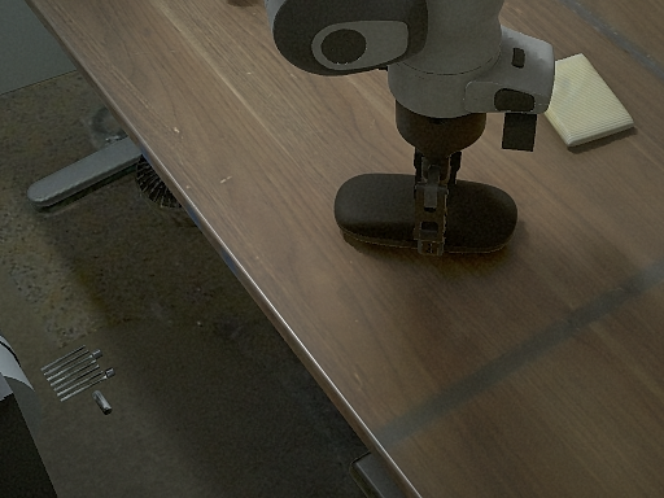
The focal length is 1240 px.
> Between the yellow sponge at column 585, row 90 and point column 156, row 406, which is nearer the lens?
yellow sponge at column 585, row 90
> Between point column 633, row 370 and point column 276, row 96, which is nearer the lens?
point column 633, row 370
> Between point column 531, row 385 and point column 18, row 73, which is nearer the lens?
point column 531, row 385
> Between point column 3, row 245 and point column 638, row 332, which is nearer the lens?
point column 638, row 332
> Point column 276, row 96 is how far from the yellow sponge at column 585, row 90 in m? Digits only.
0.31
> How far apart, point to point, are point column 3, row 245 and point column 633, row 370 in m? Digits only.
1.53
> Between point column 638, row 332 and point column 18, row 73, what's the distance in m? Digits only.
1.77
